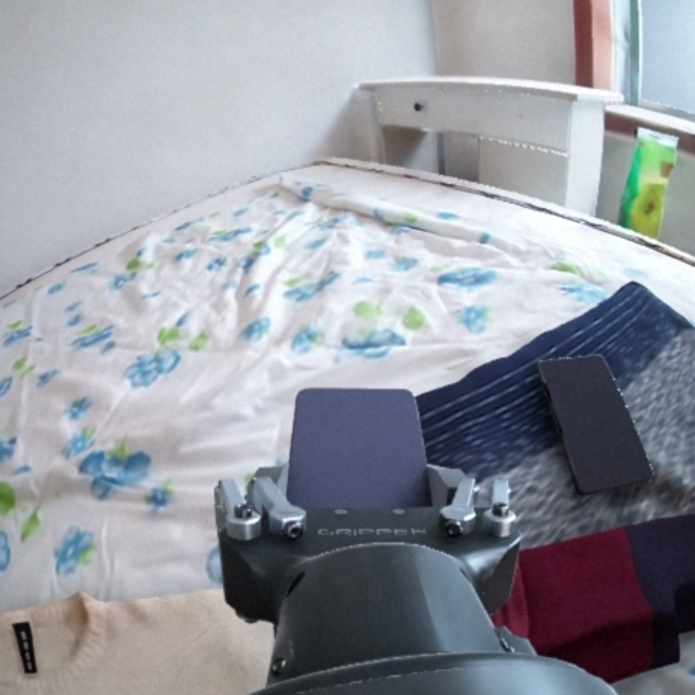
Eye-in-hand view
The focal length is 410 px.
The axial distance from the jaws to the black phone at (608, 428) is 10.8 cm.
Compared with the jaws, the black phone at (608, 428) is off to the right.
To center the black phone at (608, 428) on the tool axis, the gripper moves 25.6 cm to the right and 1.1 cm down.
